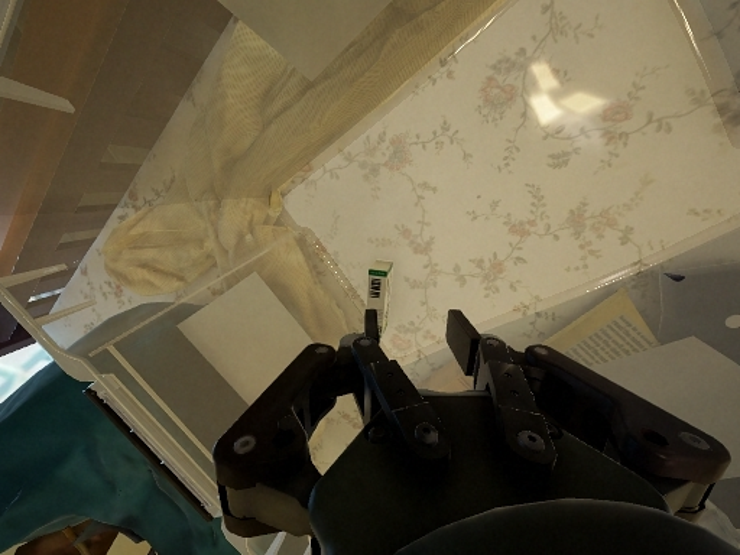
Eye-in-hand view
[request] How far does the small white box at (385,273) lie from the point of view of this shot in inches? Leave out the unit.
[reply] 13.3
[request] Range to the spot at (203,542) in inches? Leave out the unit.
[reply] 9.6
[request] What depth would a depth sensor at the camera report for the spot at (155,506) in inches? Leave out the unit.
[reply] 10.1
